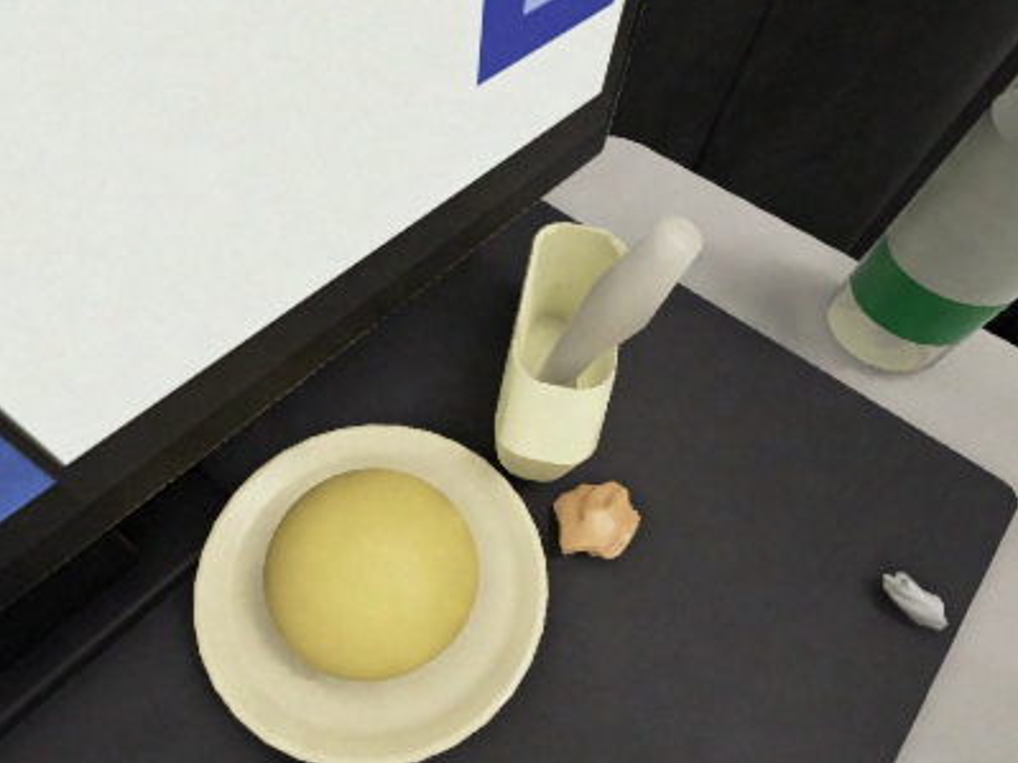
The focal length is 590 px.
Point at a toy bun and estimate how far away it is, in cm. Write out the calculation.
Position in the image: (338, 595)
Endpoints: (293, 652), (448, 497)
Span in pixels = √((448 − 293)² + (652 − 497)²) = 219 px
True span ≈ 7.1 cm
Distance from the camera = focal length × true span ÷ span in pixels = 590 × 7.1 ÷ 219 = 19.1 cm
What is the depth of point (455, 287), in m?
0.321
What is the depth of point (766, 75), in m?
0.681
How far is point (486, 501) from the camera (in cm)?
24.2
